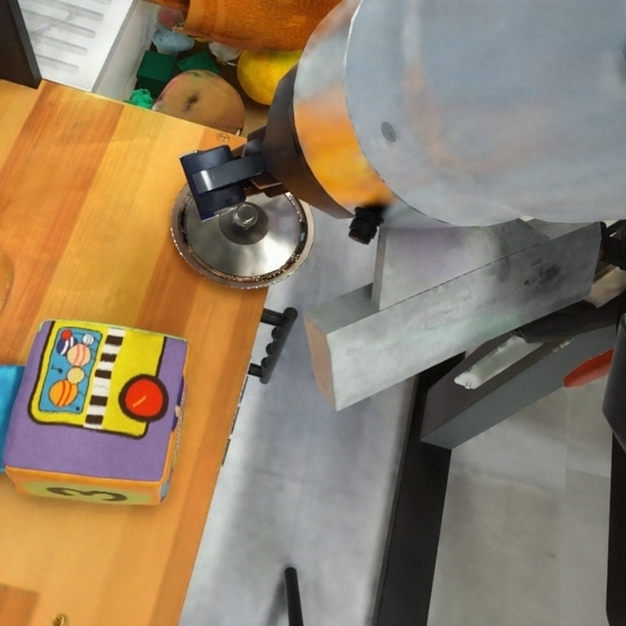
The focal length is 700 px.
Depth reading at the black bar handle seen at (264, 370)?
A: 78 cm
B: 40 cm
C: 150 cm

A: 78 cm

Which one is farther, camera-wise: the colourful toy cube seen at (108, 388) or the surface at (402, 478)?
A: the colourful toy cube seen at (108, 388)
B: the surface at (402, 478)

B: the surface at (402, 478)

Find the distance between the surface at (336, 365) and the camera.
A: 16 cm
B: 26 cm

B: 26 cm

